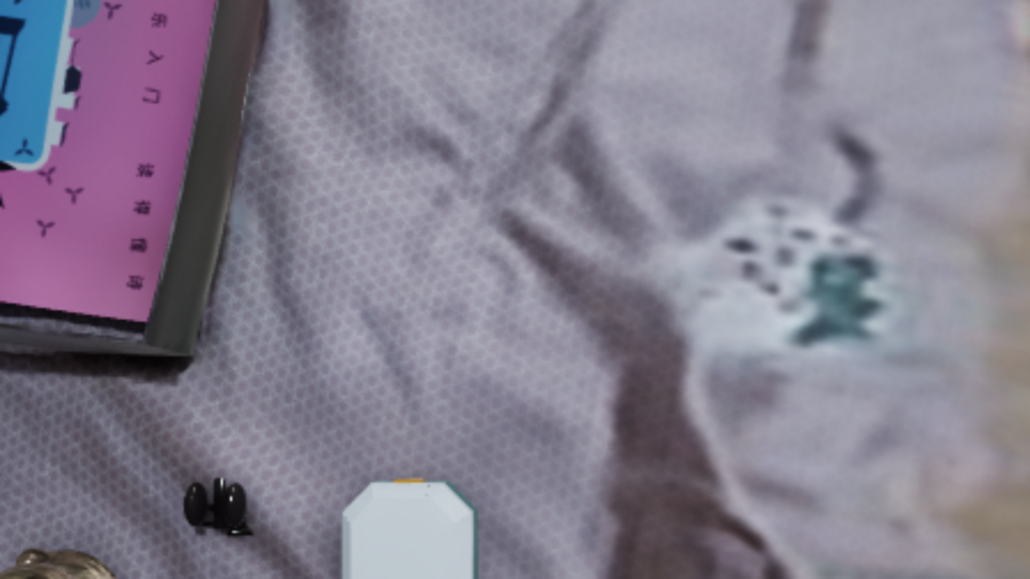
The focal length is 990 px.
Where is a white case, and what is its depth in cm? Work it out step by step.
Location: (391, 575)
Edge pixels: (343, 569), (477, 569)
Size in pixels = 477 - 343 = 134 px
True size ≈ 4.5 cm
Distance = focal length × true size / size in pixels = 990 × 4.5 / 134 = 33.2 cm
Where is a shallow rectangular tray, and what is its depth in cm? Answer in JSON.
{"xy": [214, 113], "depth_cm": 33.7}
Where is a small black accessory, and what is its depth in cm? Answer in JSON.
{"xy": [226, 511], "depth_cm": 33.9}
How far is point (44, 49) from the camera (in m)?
0.361
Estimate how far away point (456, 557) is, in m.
0.334
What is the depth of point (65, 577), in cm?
34.0
